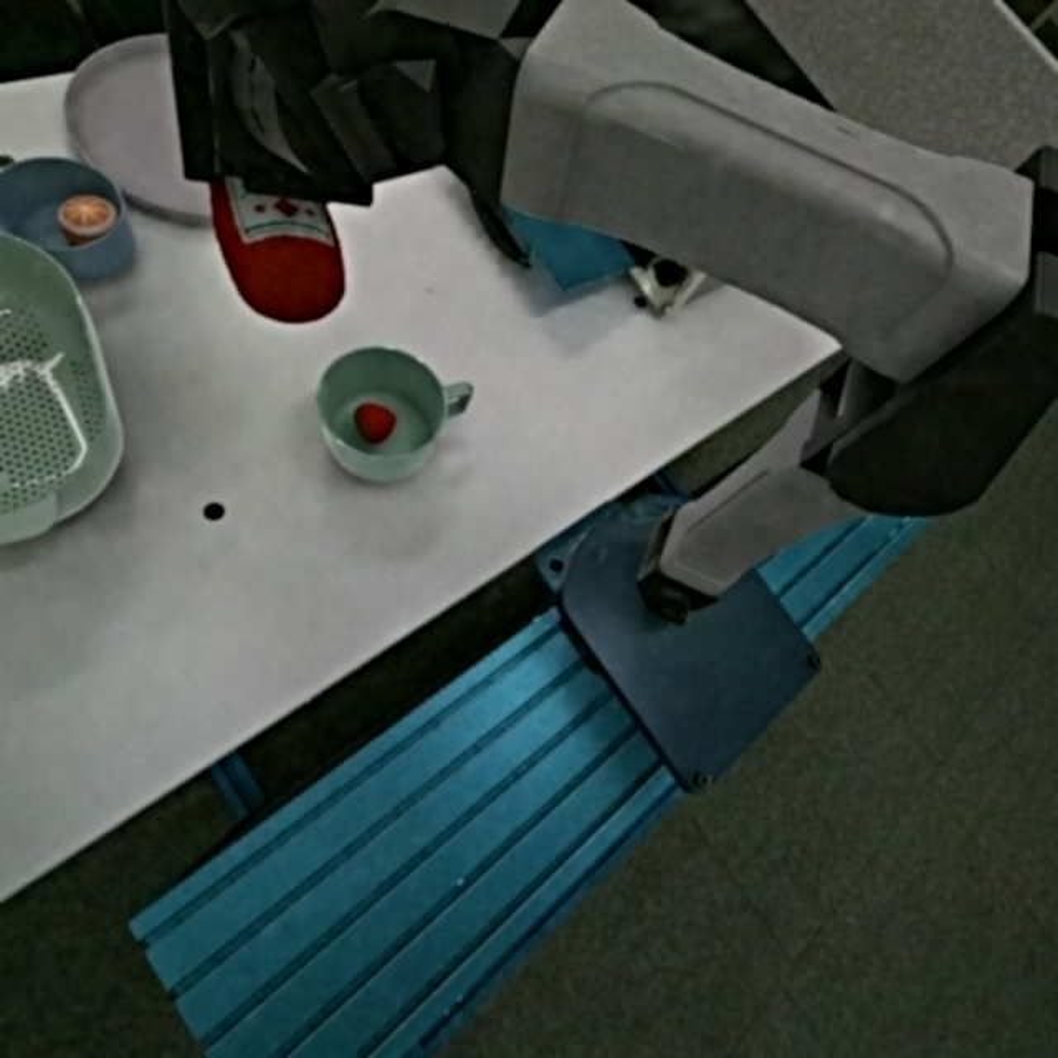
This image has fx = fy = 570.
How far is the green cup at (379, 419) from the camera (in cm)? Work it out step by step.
True span ≈ 13.6 cm
Edges: (353, 473), (412, 355)
Span in the image = √((412 − 353)² + (473 − 355)²) = 132 px
Depth = focal length × true span / span in the image = 570 × 13.6 / 132 = 58.7 cm
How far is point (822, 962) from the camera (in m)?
1.182
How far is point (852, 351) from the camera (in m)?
0.232
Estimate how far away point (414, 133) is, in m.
0.209
